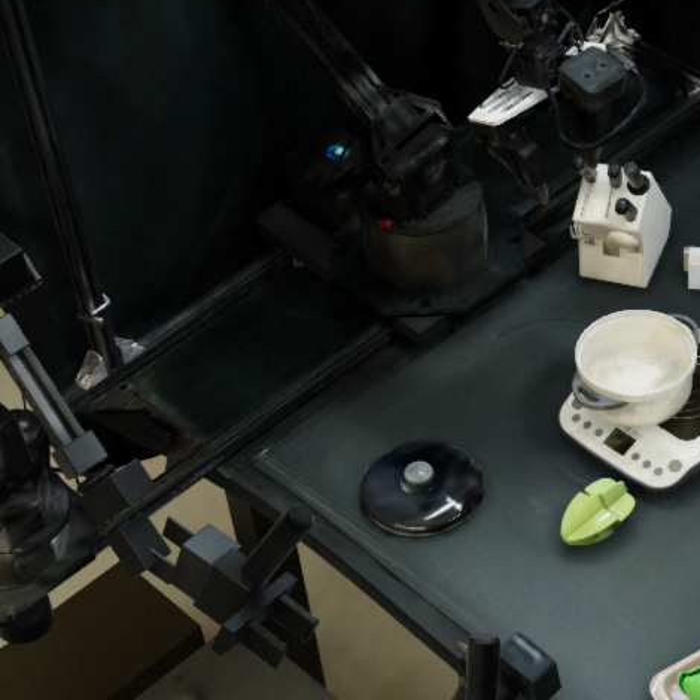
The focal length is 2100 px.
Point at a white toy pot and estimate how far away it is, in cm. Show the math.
Location: (632, 355)
Edge pixels: (574, 360), (692, 376)
Apparent size = √((692 − 574)² + (376 − 360)²) = 119 px
True size ≈ 11.4 cm
Depth = focal length × true size ÷ apparent size = 2100 × 11.4 ÷ 119 = 201.2 cm
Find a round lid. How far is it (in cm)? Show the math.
Location: (443, 477)
Edge pixels: (359, 489), (485, 489)
Apparent size = 485 − 359 = 126 px
True size ≈ 12.1 cm
Depth = focal length × true size ÷ apparent size = 2100 × 12.1 ÷ 126 = 201.7 cm
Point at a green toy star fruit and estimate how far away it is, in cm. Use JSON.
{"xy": [612, 492], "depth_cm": 194.1}
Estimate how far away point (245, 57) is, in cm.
216.1
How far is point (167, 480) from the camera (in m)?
2.036
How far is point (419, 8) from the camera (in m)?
2.257
